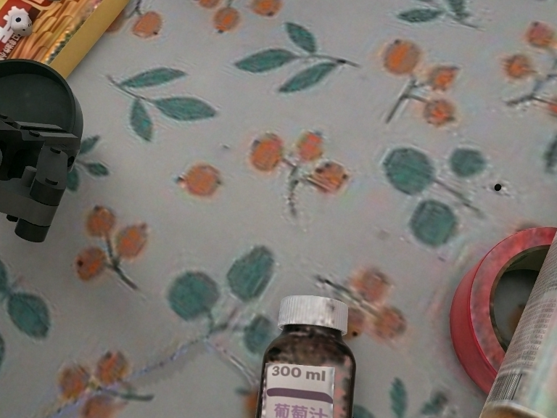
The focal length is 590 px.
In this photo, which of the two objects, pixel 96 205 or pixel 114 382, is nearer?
pixel 114 382

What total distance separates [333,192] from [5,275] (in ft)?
0.731

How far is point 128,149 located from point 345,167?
15.2cm

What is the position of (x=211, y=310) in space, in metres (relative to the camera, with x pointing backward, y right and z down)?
(-0.371, -0.042, 0.064)

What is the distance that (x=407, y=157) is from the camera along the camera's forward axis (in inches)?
15.82

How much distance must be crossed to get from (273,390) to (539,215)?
21.0 centimetres

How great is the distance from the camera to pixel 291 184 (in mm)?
398

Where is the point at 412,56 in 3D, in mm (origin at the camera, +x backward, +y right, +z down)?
(-429, 98, -112)

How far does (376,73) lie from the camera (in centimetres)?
42.5

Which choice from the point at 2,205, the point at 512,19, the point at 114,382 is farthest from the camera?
the point at 512,19

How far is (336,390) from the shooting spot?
307 mm

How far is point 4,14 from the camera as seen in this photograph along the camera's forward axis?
0.427 m

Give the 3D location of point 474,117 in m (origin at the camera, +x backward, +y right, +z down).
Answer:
(-0.410, 0.137, -0.064)

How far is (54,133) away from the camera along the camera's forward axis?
0.308m

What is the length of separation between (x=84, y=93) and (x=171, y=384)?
21.9cm

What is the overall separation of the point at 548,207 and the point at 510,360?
0.472 feet

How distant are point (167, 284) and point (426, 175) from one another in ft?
0.613

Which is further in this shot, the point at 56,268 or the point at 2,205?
the point at 56,268

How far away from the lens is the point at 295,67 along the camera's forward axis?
43.0 centimetres

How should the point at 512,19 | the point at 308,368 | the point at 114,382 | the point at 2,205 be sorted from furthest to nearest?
the point at 512,19, the point at 114,382, the point at 308,368, the point at 2,205

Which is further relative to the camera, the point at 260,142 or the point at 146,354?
the point at 260,142

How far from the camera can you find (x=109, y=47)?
17.38 inches

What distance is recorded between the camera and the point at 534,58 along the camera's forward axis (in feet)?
1.394
